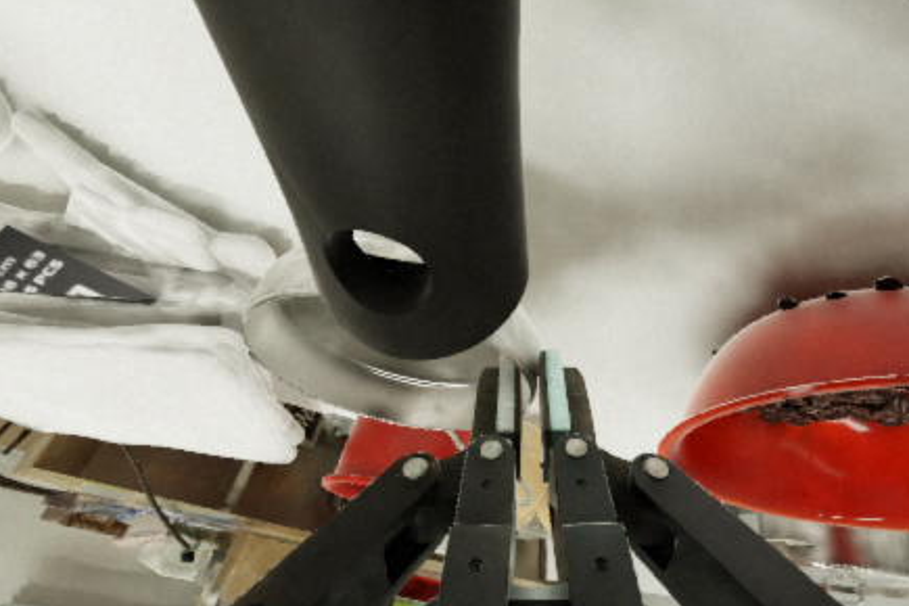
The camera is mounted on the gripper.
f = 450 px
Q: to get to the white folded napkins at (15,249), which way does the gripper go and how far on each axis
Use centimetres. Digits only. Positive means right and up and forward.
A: -20.7, +2.5, +4.6
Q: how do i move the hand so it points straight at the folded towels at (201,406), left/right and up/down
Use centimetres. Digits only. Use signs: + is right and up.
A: -16.9, -6.8
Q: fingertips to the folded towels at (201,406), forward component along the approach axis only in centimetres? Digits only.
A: 5.1
